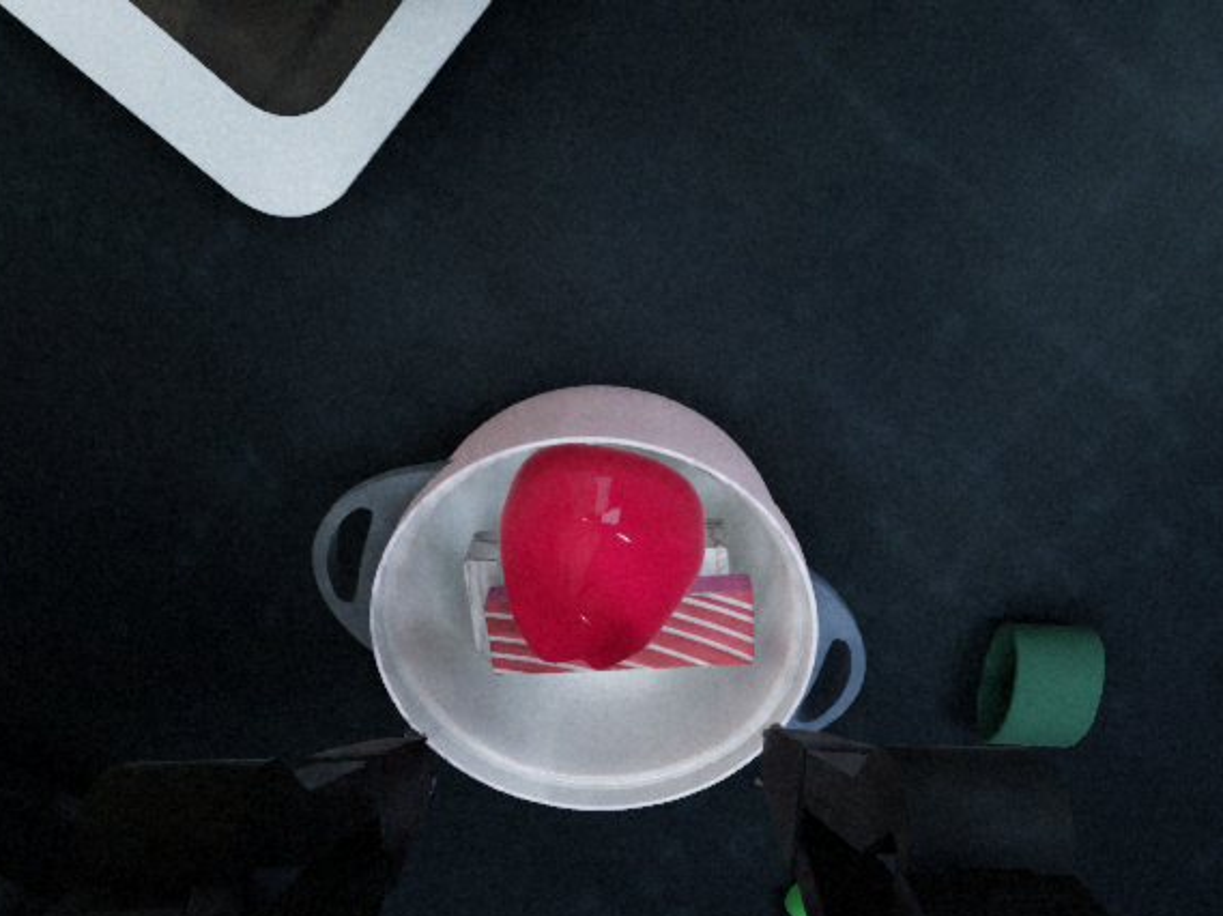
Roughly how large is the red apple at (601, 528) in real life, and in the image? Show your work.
Physical span: about 5.2 cm
Endpoints: (587, 663), (611, 447)
Span in pixels = sqrt((611 - 587)^2 + (663 - 447)^2) = 217 px
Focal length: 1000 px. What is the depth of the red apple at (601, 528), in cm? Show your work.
Depth = focal length * physical span / span in pixels = 1000 * 5.2 / 217 = 24.0 cm
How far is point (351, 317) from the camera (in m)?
0.276
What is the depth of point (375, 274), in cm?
27.1
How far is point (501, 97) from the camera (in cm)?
24.9
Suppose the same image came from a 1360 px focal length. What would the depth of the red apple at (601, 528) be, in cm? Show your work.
Depth = focal length * physical span / span in pixels = 1360 * 5.2 / 217 = 32.6 cm
